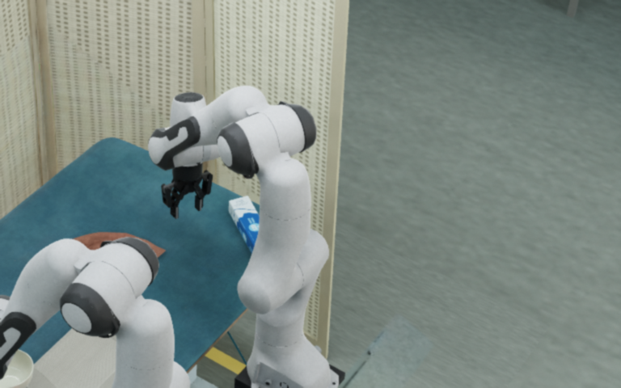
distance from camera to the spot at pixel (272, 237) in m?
around 2.93 meters
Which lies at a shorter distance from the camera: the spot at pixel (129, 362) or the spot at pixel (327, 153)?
the spot at pixel (129, 362)
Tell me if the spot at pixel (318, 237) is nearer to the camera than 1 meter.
no
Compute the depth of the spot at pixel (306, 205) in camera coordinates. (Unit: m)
around 2.90 meters
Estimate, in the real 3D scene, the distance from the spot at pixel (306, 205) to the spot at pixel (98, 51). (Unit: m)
around 1.34 meters
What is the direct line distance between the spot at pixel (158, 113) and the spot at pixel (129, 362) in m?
around 1.66 meters
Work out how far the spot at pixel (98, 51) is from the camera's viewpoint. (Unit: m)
around 4.01 meters
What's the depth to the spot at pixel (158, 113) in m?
around 4.11 meters
